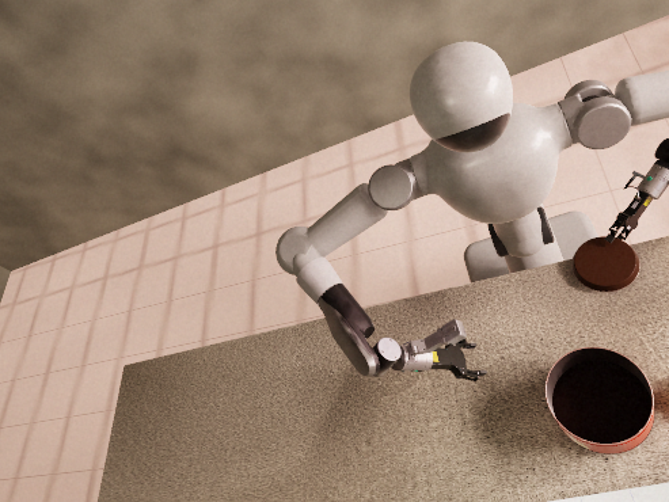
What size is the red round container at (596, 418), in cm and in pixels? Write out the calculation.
Physical span ≈ 22.5 cm
Opposite edges: (599, 347), (599, 452)
Span in the image = 452 - 347 = 105 px
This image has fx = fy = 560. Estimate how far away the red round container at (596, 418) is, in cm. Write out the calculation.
Depth = focal length · physical span / span in the image = 560 · 22.5 / 105 = 120.0 cm
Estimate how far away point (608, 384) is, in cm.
129.4
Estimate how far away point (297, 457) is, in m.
1.56
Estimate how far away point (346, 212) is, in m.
1.34
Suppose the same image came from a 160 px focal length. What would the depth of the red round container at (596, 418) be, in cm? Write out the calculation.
Depth = focal length · physical span / span in the image = 160 · 22.5 / 105 = 34.3 cm
